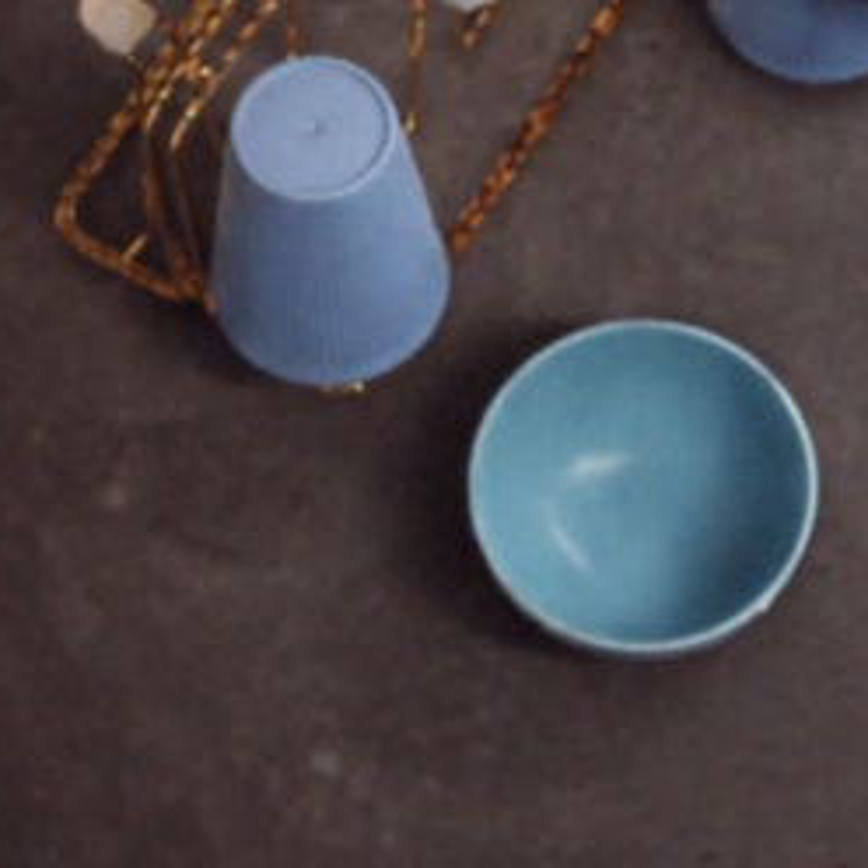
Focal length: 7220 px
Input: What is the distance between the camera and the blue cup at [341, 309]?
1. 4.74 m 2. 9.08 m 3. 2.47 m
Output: 3
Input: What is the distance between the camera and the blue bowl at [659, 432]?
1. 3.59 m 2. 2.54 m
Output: 2
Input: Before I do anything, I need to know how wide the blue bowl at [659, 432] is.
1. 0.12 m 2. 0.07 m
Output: 1
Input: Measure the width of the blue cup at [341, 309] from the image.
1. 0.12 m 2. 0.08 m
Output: 2
